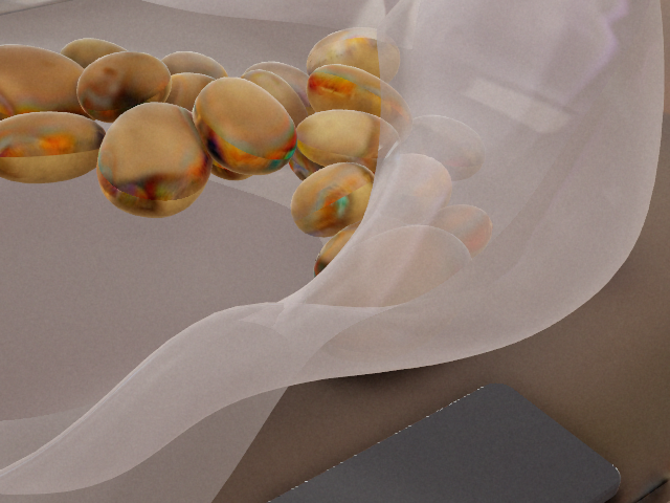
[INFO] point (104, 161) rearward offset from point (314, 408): 0.081 metres
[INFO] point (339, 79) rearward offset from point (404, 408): 0.127 metres
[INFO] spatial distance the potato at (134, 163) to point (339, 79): 0.127 metres
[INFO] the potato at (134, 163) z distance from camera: 0.574 metres
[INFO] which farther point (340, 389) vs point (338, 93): point (338, 93)
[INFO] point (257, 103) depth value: 0.590 metres
